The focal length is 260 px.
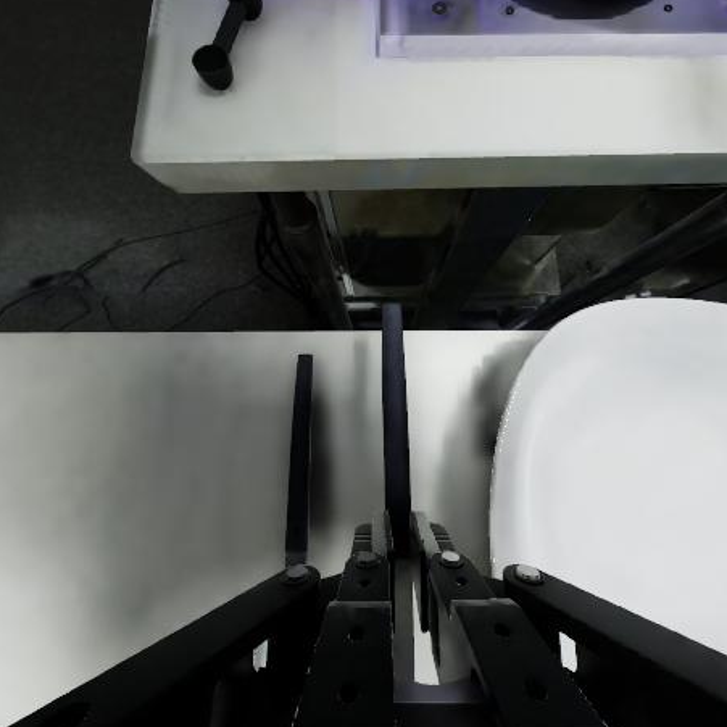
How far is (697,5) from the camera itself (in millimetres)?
171

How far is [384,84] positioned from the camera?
0.189 metres

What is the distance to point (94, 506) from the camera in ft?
0.543

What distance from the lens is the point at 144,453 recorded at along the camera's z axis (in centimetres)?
17.0

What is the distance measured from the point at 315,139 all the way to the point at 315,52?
7.2 cm

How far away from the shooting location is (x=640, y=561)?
0.422ft

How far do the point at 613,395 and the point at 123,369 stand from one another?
314 millimetres

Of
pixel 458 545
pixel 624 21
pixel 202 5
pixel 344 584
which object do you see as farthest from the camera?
pixel 202 5

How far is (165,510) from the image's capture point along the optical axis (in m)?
0.161

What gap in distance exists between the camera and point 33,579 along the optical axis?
0.159 m

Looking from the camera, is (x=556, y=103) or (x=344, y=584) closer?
(x=344, y=584)

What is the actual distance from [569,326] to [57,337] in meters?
0.315

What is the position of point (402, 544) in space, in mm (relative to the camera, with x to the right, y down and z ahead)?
(18, 79, 106)

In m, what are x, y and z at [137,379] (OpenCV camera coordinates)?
(-0.144, 0.013, 0.180)

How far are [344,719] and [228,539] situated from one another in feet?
0.526

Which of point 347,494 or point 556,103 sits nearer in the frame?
point 347,494

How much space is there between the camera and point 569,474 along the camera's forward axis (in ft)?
0.461

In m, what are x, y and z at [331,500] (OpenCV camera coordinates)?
(-0.017, 0.085, 0.154)

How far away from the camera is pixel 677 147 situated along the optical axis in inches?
6.41

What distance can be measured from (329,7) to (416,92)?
0.098 m

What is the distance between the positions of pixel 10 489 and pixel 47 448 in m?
0.030

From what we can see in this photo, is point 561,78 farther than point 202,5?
No

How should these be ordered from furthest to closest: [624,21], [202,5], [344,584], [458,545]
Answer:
[202,5] > [624,21] > [458,545] > [344,584]
